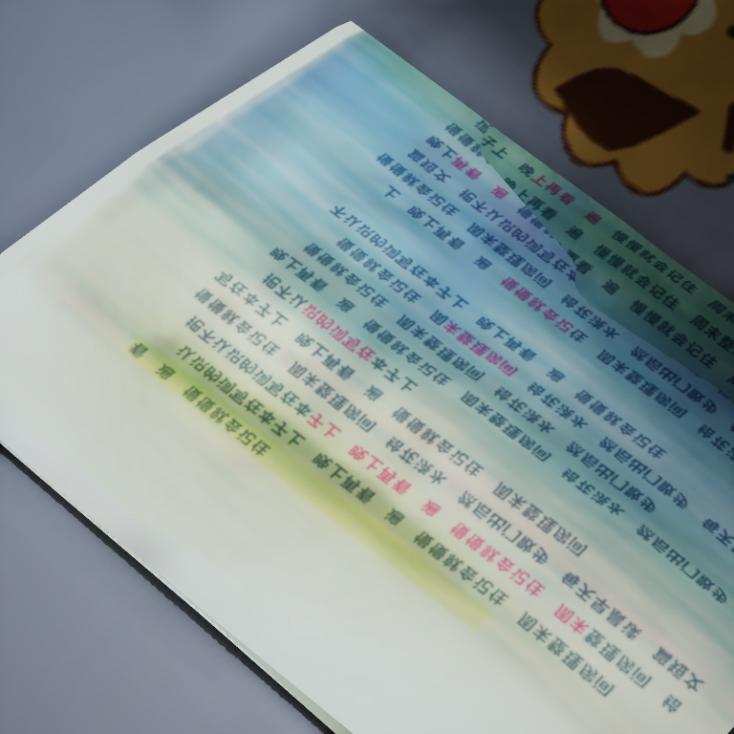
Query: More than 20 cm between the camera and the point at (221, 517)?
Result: Yes
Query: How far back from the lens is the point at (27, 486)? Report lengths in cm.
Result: 47.9
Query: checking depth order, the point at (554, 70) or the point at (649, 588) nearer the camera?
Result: point at (649, 588)
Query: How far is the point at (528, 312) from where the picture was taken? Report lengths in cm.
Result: 50.9
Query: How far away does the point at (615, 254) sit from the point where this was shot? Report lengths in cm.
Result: 52.2
